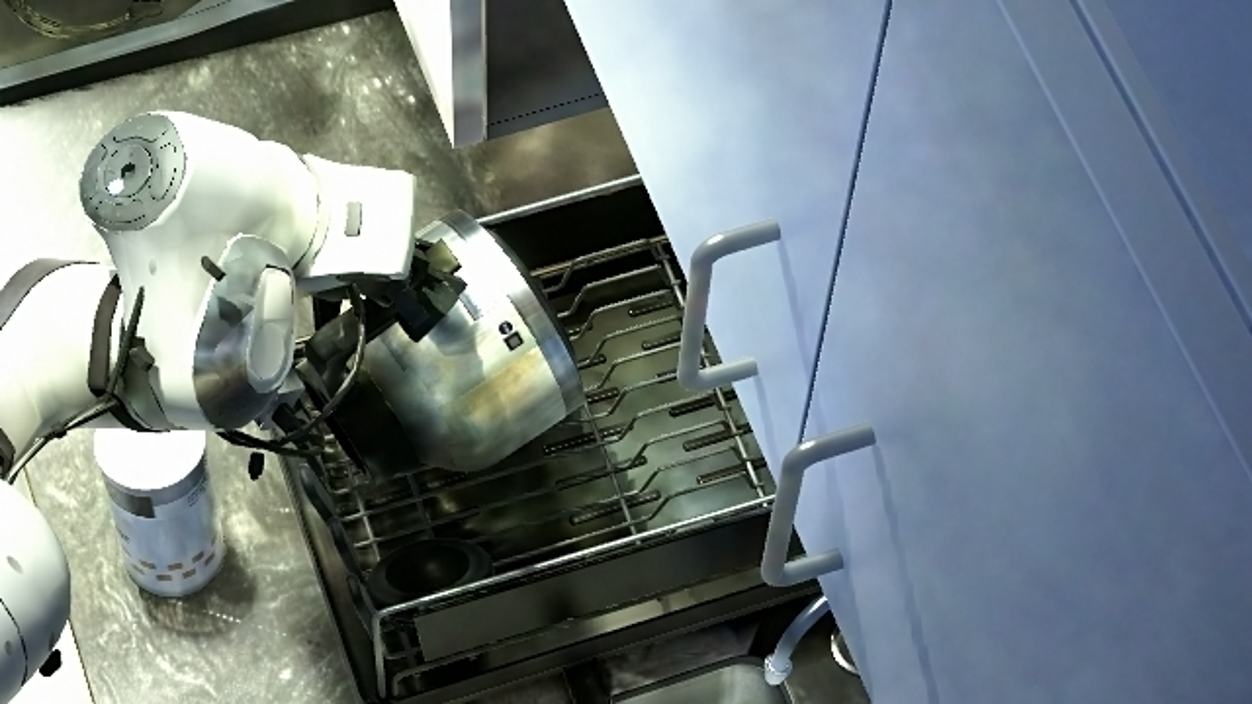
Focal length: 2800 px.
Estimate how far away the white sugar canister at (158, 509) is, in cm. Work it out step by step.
Real size ≈ 7.3 cm
Edges: (113, 518), (216, 499)
Size in the image = √((216 − 113)² + (518 − 499)²) = 105 px
Depth = focal length × real size ÷ size in the image = 2800 × 7.3 ÷ 105 = 194.7 cm
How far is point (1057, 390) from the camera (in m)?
0.74
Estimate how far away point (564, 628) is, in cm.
203.9
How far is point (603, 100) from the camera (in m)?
1.72
